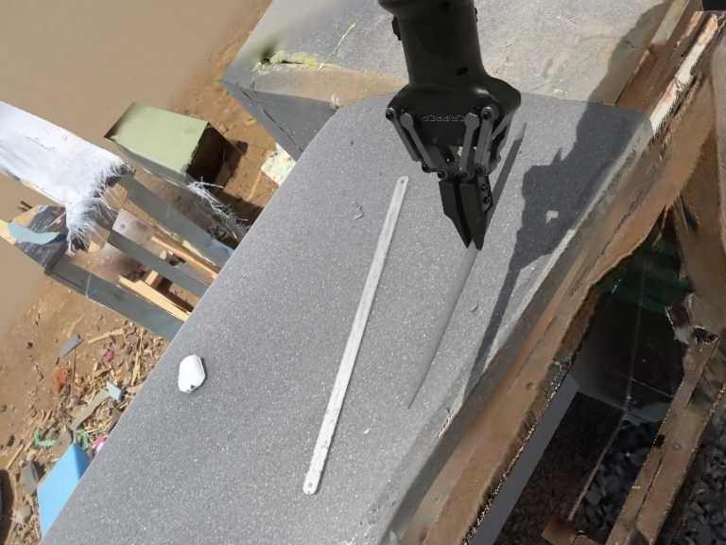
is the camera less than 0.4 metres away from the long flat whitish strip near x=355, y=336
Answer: No
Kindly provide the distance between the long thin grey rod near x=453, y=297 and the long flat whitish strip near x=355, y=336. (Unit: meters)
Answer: Roughly 0.121 metres
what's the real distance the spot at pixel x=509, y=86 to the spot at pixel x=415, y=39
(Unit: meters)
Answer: Roughly 0.068 metres
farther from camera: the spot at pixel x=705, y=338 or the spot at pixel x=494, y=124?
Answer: The spot at pixel x=705, y=338
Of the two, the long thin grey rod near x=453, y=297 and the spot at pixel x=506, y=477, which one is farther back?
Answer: The spot at pixel x=506, y=477
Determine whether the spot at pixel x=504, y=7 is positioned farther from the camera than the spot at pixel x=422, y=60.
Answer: Yes
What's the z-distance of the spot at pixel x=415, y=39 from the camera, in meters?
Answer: Roughly 0.415 metres
